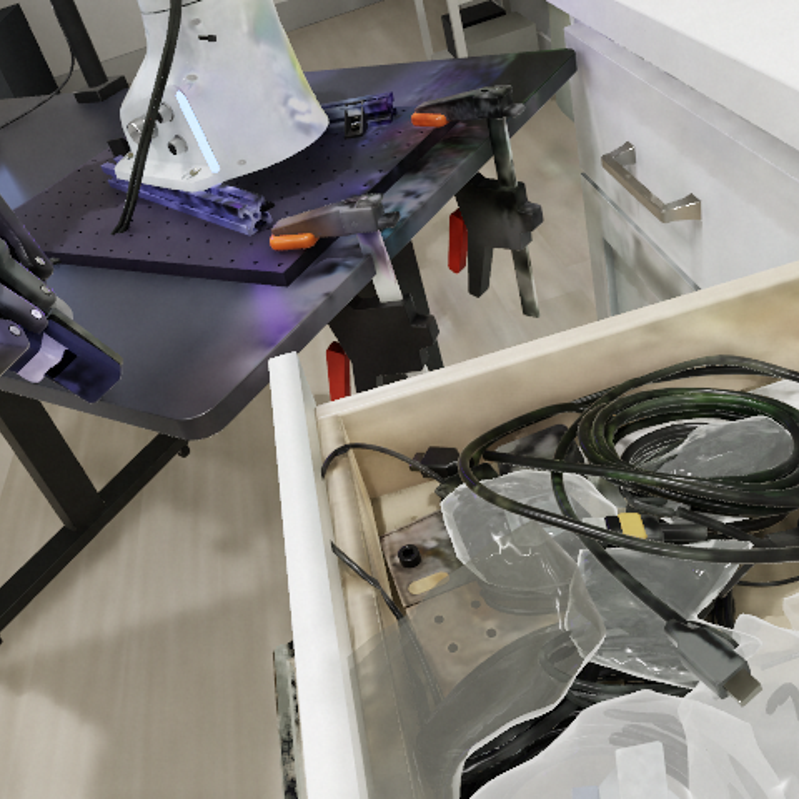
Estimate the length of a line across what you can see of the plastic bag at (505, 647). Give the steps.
Physical span ≈ 12.0 cm
Edges: (363, 765), (584, 583)
Span in the image = sqrt((584 - 363)^2 + (765 - 583)^2) = 286 px
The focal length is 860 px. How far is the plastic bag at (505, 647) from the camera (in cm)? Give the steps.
Depth = focal length * physical span / span in the image = 860 * 12.0 / 286 = 36.1 cm
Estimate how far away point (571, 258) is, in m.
2.200
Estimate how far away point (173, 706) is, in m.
1.435
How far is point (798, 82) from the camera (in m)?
0.478
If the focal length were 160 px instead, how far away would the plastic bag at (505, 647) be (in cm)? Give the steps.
Depth = focal length * physical span / span in the image = 160 * 12.0 / 286 = 6.7 cm
